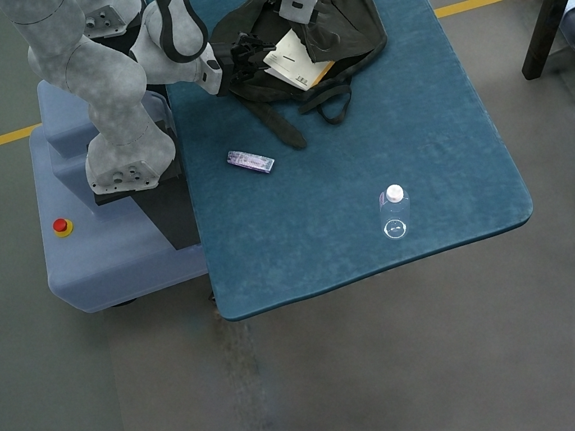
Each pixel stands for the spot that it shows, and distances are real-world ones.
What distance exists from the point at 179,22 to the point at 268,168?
1.259 feet

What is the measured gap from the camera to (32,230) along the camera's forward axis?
2.40 meters

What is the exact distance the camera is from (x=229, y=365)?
2.07 m

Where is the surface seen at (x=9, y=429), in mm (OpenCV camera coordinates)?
(-934, 719, 2091)

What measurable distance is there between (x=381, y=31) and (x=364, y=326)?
0.98 meters

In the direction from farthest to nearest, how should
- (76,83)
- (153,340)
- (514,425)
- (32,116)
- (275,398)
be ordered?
1. (32,116)
2. (153,340)
3. (275,398)
4. (514,425)
5. (76,83)

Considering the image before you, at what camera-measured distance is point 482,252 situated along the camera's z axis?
82.54 inches

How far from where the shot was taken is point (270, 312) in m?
2.12

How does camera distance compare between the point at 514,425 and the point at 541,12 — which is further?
the point at 541,12

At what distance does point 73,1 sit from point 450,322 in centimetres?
148.9

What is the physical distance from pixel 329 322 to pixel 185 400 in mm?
540

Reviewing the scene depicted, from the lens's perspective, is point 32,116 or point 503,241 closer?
point 503,241

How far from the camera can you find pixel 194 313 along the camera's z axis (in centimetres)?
216.3

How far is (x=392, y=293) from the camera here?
82.12 inches

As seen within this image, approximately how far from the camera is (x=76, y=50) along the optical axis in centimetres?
116.2

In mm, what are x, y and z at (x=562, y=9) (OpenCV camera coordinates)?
(896, -670, 2022)

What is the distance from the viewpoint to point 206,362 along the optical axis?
208.4 cm

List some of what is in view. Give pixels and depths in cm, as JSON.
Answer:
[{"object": "slim box", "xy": [263, 161], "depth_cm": 145.1}, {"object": "clear water bottle", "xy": [400, 223], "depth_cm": 125.5}]
